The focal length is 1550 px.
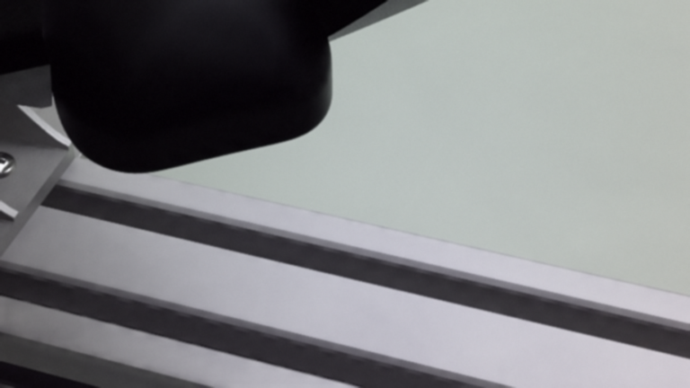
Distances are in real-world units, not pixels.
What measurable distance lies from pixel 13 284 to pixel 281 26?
173 mm

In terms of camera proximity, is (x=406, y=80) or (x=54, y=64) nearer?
(x=54, y=64)

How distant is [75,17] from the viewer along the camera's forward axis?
34.9 centimetres

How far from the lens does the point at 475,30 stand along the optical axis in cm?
63.4

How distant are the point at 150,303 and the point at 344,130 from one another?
14.8 cm

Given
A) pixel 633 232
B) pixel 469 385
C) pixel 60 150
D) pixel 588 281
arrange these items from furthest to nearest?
1. pixel 633 232
2. pixel 60 150
3. pixel 588 281
4. pixel 469 385

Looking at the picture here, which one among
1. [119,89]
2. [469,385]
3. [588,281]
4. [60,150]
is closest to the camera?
[119,89]

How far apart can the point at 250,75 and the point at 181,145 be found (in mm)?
21

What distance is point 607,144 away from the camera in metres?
0.578

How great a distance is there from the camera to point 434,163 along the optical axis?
0.571 m

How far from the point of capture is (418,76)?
0.611m

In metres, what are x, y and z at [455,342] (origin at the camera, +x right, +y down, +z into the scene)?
(0.032, 0.043, 0.447)

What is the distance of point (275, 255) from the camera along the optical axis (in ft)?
1.611

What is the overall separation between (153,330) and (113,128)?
5.72 inches

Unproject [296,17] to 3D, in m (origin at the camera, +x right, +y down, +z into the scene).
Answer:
(-0.011, -0.040, 0.352)

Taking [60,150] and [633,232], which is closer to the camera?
[60,150]

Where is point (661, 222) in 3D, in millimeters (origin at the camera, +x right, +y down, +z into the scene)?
(111, 10, 545)

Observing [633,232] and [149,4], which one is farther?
[633,232]

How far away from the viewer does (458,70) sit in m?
0.614

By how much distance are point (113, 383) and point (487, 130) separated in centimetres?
19.8

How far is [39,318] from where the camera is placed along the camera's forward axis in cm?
45.7

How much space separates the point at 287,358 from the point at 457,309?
0.172ft

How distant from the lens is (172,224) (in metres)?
0.501
